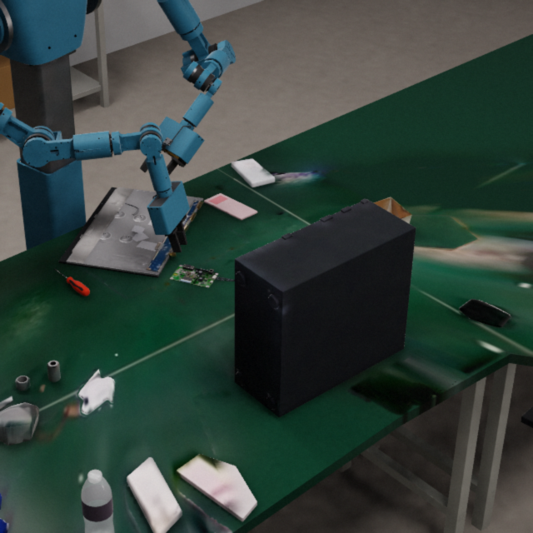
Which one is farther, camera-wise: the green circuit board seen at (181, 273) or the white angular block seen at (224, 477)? I think the green circuit board.
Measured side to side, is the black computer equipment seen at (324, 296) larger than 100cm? No
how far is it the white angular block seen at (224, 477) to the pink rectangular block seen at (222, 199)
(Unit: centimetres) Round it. Estimated: 117cm.
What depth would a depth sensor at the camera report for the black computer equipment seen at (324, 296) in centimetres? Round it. Close to 282cm.
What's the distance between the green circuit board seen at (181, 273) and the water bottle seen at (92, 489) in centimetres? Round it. 103cm or so.
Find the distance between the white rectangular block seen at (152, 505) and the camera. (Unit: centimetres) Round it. The camera is 265cm from the white rectangular block seen at (152, 505).
